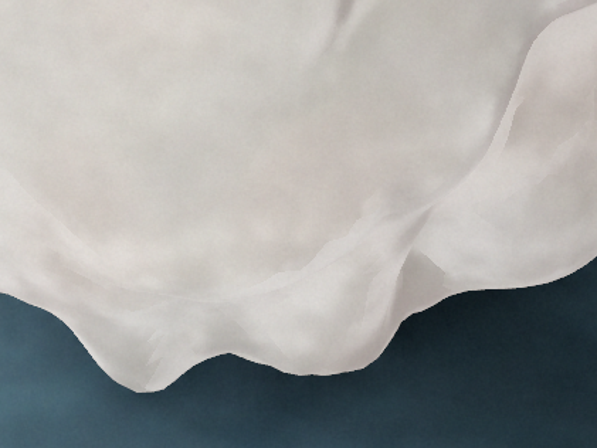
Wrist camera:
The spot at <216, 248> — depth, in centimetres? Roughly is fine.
12 cm
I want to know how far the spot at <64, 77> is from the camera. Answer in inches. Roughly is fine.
5 in
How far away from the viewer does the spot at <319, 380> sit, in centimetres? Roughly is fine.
20 cm
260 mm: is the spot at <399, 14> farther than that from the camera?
no
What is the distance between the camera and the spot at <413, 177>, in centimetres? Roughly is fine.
13 cm
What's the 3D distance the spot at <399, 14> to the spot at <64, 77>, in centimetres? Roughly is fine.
3 cm
